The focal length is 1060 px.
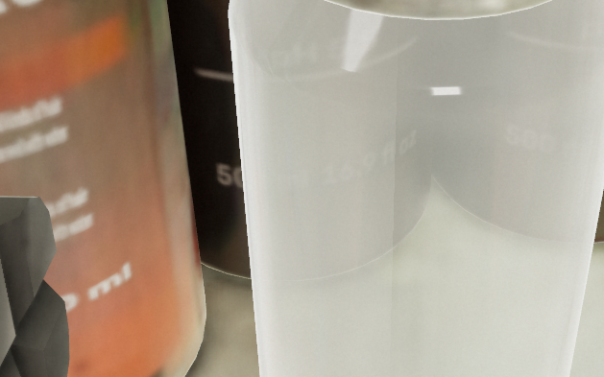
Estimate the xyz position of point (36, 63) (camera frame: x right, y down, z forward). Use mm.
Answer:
(-34, -16, 139)

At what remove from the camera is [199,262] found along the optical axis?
7.71 inches

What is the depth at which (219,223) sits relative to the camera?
208 millimetres

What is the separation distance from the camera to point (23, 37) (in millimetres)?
136

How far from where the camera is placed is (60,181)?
0.494 feet

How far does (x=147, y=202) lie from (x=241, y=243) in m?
0.046

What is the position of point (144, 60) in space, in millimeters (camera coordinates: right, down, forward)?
(-23, -19, 156)

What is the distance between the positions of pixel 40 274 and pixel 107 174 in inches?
3.16

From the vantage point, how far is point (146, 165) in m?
0.163

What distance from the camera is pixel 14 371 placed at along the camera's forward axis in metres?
0.073

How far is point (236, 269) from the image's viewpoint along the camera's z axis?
0.214 meters

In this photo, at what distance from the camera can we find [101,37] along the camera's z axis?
0.145m

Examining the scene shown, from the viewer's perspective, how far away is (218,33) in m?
0.180

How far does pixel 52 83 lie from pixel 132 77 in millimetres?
14

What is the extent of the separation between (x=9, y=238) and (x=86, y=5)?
75 millimetres

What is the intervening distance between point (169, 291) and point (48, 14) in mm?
59

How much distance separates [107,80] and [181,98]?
0.045 metres

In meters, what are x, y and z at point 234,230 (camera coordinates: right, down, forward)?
(-0.013, 0.008, 0.208)
